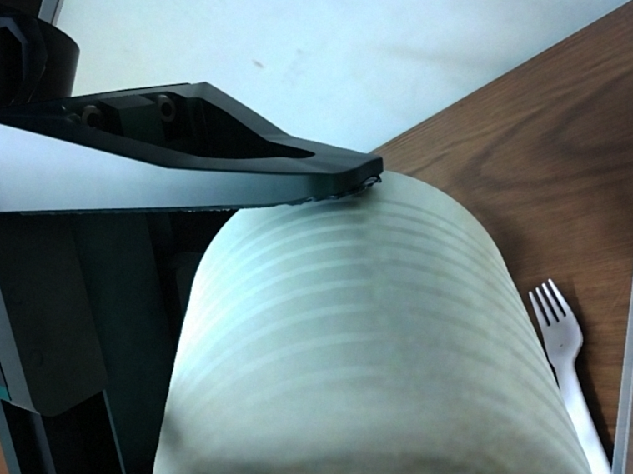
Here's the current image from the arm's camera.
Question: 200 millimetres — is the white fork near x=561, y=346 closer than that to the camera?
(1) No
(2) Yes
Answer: 1

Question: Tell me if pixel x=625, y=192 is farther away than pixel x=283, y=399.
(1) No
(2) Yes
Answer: 2

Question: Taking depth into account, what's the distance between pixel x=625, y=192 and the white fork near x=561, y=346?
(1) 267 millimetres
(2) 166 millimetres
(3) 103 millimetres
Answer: 3

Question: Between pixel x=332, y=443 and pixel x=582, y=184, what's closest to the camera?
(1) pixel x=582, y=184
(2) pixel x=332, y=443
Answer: 2

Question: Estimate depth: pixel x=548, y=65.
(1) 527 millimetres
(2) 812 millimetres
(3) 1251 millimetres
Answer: 1

